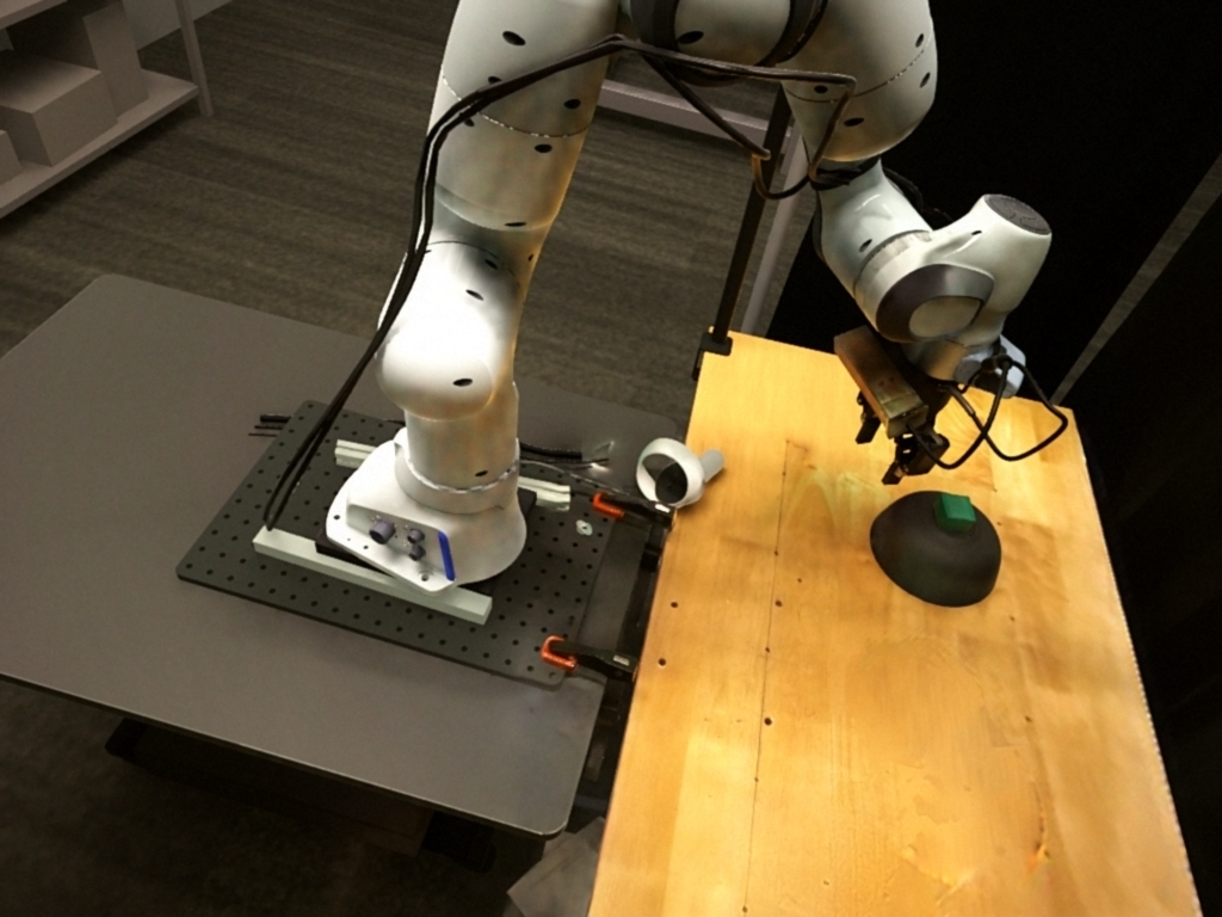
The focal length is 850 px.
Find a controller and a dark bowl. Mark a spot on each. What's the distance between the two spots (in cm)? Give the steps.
Controller: pixel (674, 484), depth ~ 110.2 cm
Dark bowl: pixel (934, 565), depth ~ 103.8 cm
Difference in the image plane ~ 32.8 cm
Depth difference = 110.2 - 103.8 = 6.4 cm
Total distance = sqrt(difference in the image plane**2 + depth difference**2) = sqrt(32.8**2 + 6.4**2) = 33.4 cm
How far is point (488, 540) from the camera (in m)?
0.912
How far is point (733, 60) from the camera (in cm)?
50.1
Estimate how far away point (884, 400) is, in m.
0.862
